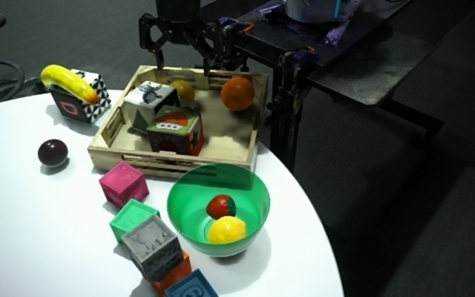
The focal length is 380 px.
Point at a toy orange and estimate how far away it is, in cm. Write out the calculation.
Location: (238, 95)
Edge pixels: (221, 93), (254, 93)
Span in the image = 254 - 221 = 33 px
True span ≈ 7.0 cm
Distance = focal length * true span / span in the image = 380 * 7.0 / 33 = 80.6 cm
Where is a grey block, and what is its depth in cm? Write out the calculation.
Location: (155, 258)
Edge pixels: (136, 225), (170, 270)
Span in the image = sqrt((170 - 136)^2 + (270 - 225)^2) = 56 px
True span ≈ 7.5 cm
Distance = focal length * true span / span in the image = 380 * 7.5 / 56 = 50.9 cm
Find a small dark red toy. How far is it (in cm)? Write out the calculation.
Location: (53, 155)
Edge pixels: (53, 139), (53, 167)
Span in the image = 167 - 139 = 28 px
True span ≈ 5.2 cm
Distance = focal length * true span / span in the image = 380 * 5.2 / 28 = 70.6 cm
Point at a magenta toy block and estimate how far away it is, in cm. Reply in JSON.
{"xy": [117, 183], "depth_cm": 63.0}
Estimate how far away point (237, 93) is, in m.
0.785
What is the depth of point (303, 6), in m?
0.911
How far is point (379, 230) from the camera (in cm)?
146.0
